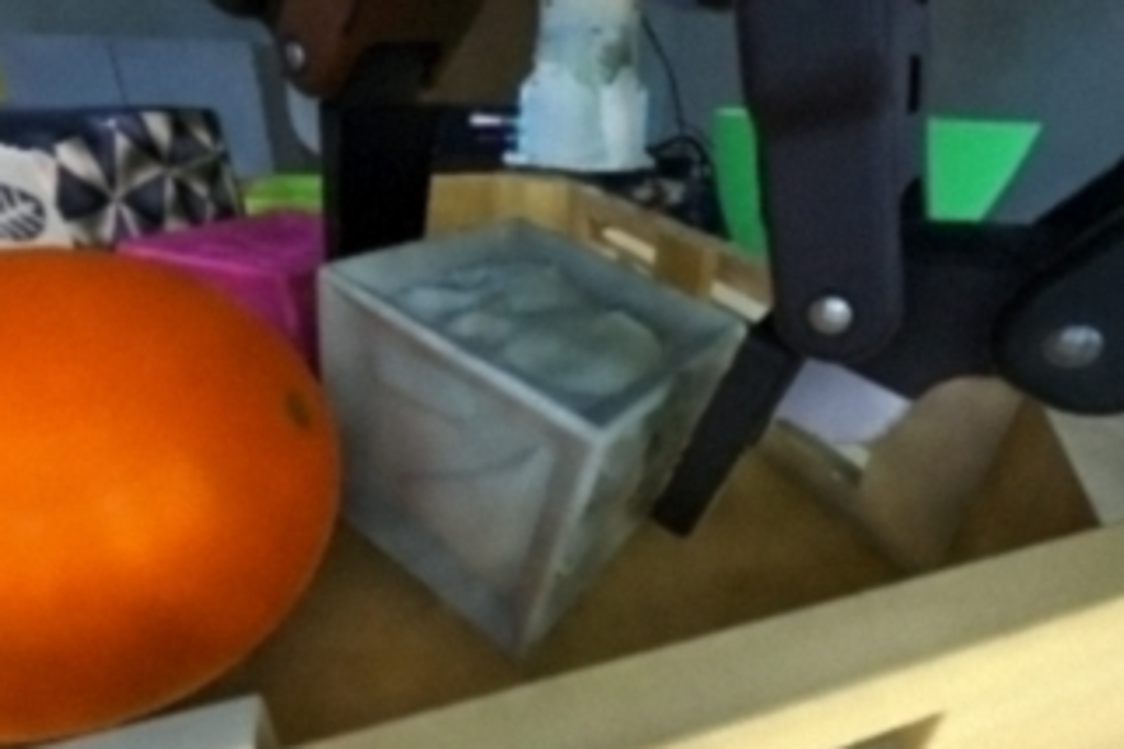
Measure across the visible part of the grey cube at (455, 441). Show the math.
Real size ~ 7.5 cm
Opposite edges: (392, 557), (567, 238)
Size in pixels = sqrt((567 - 392)**2 + (557 - 238)**2) = 364 px
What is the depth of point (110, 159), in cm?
16.3
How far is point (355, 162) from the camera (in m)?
0.101
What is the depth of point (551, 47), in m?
0.631
